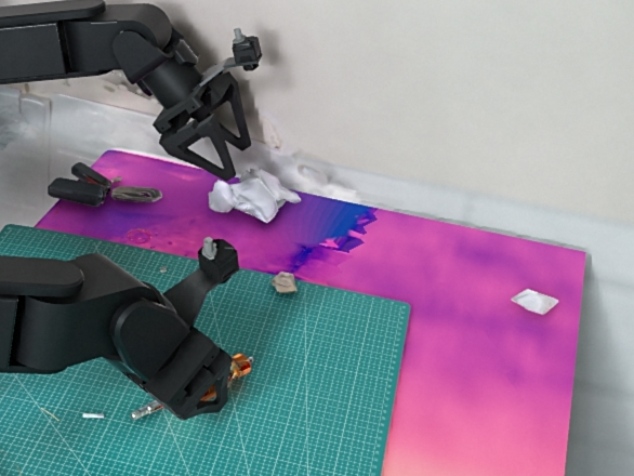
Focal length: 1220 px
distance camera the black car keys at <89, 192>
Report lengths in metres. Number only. 1.38
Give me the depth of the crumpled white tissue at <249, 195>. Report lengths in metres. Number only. 1.40
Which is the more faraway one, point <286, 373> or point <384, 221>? point <384, 221>
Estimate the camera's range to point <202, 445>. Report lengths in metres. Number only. 1.04
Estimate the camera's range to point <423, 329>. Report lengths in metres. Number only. 1.26
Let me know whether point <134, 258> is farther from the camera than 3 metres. no
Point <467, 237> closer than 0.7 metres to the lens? no
